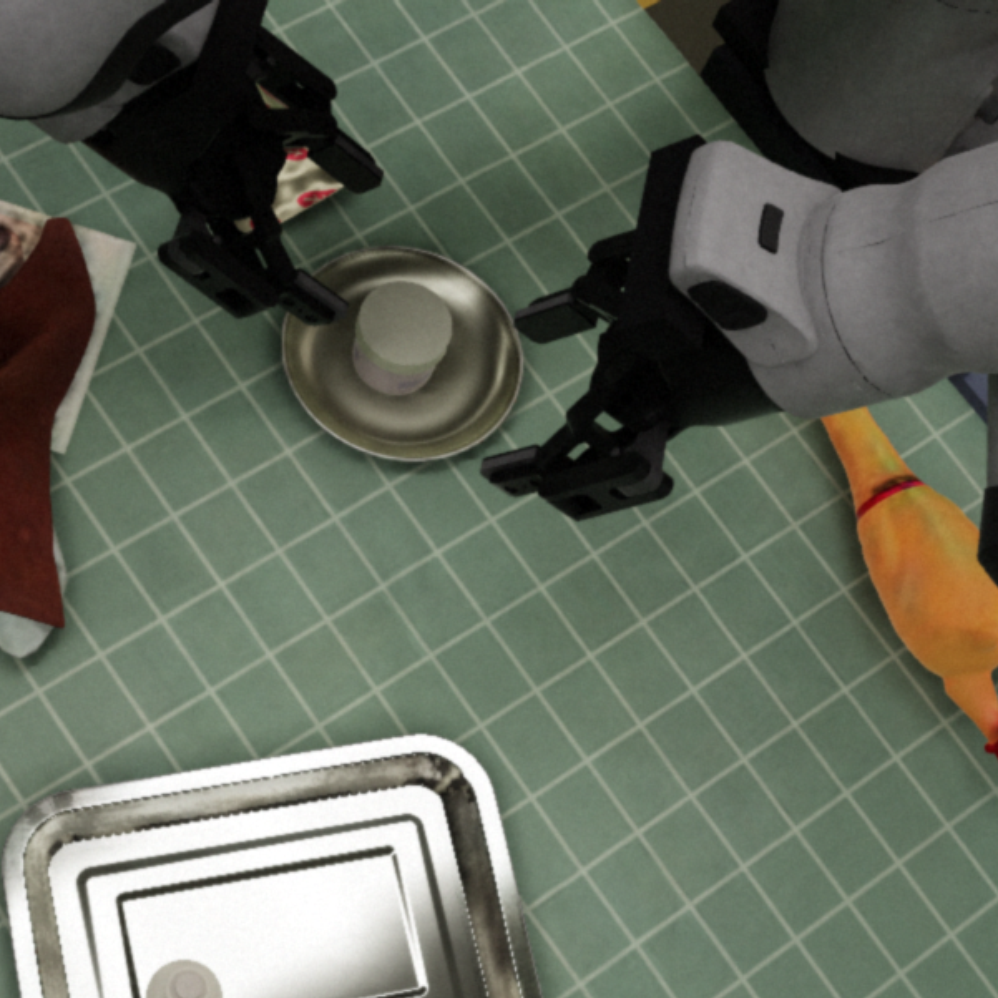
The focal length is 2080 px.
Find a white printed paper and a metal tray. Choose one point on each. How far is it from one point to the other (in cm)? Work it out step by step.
White printed paper: pixel (9, 238), depth ≈ 117.1 cm
Metal tray: pixel (381, 880), depth ≈ 108.3 cm
Gap across the image ≈ 41.0 cm
Depth gap = 117.1 - 108.3 = 8.8 cm
Straight-line distance = sqrt(gap across the image^2 + depth gap^2) = sqrt(41.0^2 + 8.8^2) = 41.9 cm
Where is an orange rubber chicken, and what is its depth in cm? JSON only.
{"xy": [972, 643], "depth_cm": 113.0}
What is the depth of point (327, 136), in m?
1.076
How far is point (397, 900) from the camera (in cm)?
108.1
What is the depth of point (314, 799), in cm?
109.0
